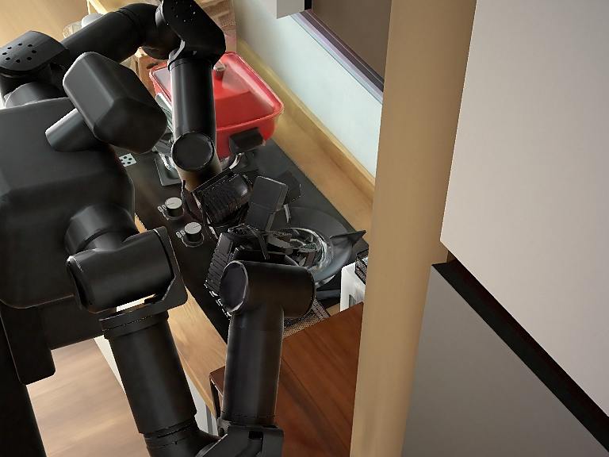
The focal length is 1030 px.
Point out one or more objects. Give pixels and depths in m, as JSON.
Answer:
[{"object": "red pot lid", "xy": [247, 97], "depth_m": 2.336}, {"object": "stove fixture", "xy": [338, 243], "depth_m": 2.226}]

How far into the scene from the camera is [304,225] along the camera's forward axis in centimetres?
227.5

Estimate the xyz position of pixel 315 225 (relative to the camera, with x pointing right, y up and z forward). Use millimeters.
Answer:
(25, 6, 2271)

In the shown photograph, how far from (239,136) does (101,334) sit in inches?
29.10

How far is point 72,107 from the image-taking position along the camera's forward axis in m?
1.579

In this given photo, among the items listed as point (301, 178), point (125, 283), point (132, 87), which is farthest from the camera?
point (301, 178)

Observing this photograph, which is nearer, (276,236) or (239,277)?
(239,277)

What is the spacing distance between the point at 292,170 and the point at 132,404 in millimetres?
1129

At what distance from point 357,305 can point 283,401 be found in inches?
9.28

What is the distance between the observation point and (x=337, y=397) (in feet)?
5.476

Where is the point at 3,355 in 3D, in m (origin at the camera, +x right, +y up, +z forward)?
(-0.479, -0.201, 1.646)

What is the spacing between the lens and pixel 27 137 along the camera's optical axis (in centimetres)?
151.3

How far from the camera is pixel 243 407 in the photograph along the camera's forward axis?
1421 millimetres

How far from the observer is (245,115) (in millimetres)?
2324

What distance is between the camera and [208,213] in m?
1.766

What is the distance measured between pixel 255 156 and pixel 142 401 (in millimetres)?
1167

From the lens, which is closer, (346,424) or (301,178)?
(346,424)

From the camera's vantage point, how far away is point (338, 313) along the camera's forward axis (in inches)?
70.48
